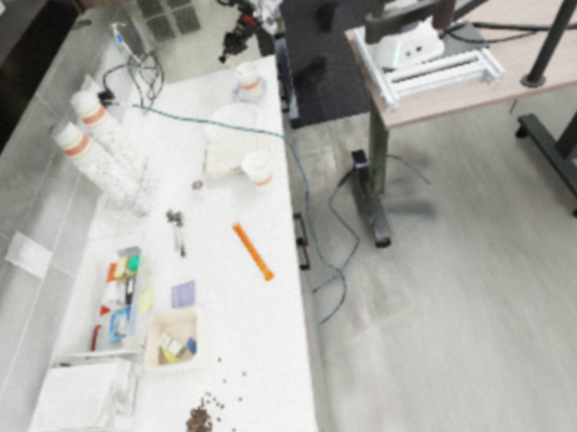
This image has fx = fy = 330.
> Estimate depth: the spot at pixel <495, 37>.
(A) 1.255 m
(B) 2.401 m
A
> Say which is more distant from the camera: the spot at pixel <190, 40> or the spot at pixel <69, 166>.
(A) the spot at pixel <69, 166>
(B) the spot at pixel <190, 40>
B
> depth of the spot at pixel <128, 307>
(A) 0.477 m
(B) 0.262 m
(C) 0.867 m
C
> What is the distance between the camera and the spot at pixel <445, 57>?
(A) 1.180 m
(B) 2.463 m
A
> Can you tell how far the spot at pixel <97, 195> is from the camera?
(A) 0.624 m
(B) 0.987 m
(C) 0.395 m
B
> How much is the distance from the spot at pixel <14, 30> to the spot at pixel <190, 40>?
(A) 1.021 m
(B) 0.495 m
A
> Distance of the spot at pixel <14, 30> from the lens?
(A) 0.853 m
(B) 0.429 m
B
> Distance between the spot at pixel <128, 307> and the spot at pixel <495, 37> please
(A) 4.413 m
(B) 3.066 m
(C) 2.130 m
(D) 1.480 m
D
